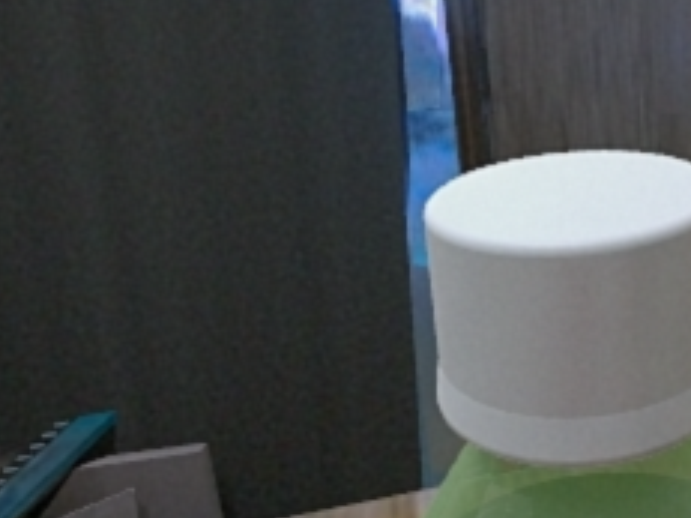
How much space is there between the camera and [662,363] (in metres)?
0.068

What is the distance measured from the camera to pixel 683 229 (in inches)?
2.55

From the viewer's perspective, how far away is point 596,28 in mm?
1423

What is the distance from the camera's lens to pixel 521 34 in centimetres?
143.9

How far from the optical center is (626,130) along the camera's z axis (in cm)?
149.0

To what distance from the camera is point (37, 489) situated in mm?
1474

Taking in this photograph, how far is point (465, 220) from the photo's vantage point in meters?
0.074
